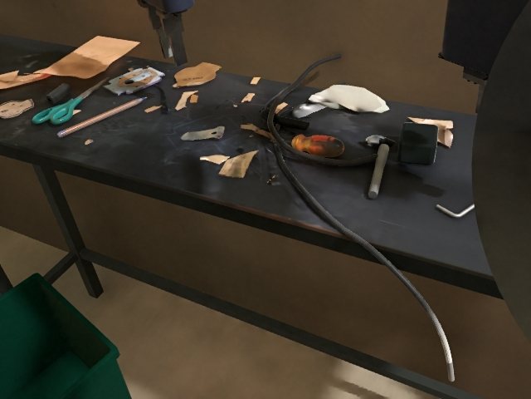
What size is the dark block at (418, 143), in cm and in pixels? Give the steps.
Physical span ~ 4.8 cm
Edges: (399, 141), (437, 145)
Span in the image = sqrt((437 - 399)**2 + (145 - 141)**2) = 38 px
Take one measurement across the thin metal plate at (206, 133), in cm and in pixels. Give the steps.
Physical span ~ 6.4 cm
Edges: (182, 134), (223, 131)
Span in the image = sqrt((223 - 182)**2 + (134 - 131)**2) = 41 px
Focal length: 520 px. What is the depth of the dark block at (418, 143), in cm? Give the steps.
Distance = focal length * physical span / span in the image = 520 * 4.8 / 38 = 65.7 cm
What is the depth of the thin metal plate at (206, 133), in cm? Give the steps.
Distance = focal length * physical span / span in the image = 520 * 6.4 / 41 = 81.2 cm
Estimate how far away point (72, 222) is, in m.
1.541
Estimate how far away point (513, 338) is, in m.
1.124
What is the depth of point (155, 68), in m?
0.985
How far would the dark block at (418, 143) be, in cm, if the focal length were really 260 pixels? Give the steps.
Distance = focal length * physical span / span in the image = 260 * 4.8 / 38 = 32.8 cm
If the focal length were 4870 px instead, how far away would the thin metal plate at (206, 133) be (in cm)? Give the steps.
Distance = focal length * physical span / span in the image = 4870 * 6.4 / 41 = 760.2 cm
